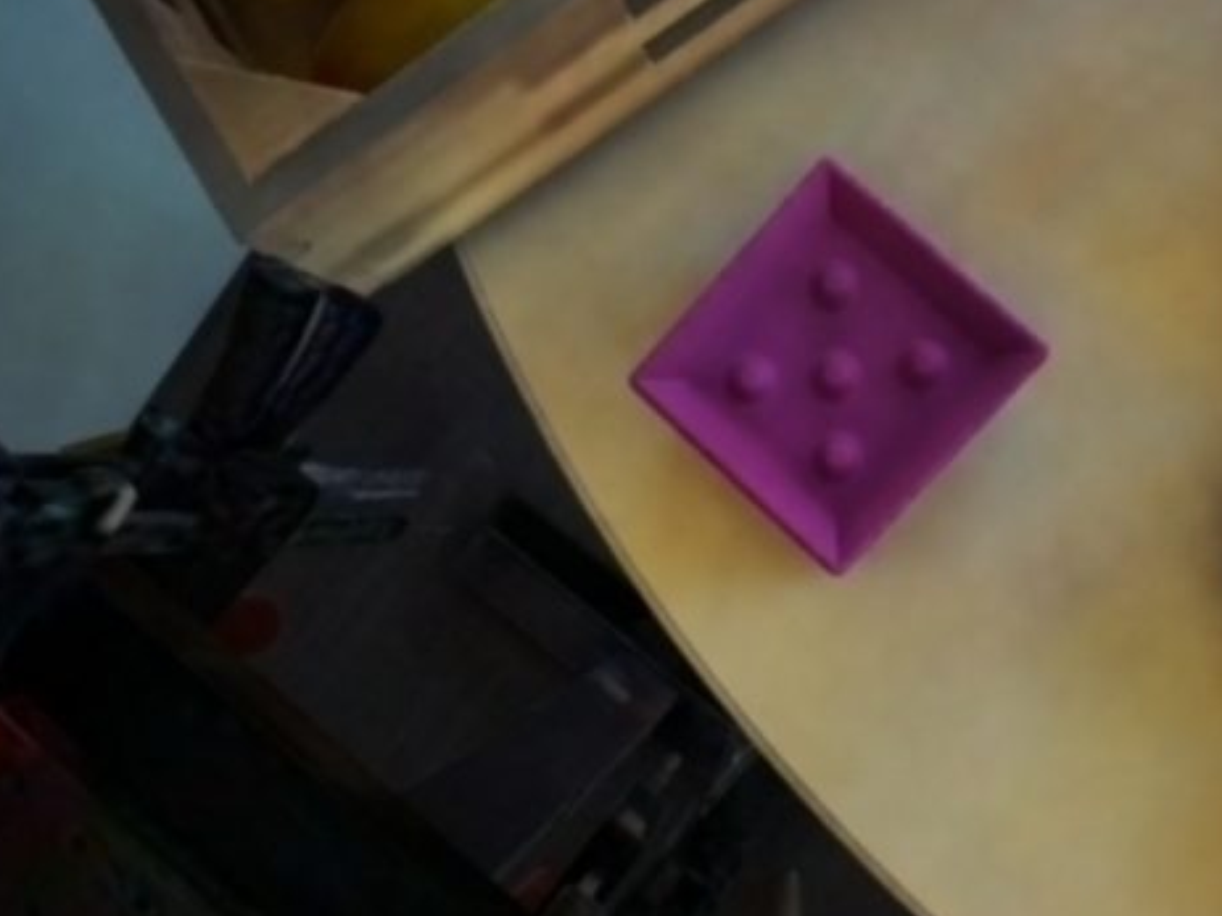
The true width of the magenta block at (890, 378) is 5.3 centimetres.
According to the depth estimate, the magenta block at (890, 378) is 18.0 centimetres from the camera.
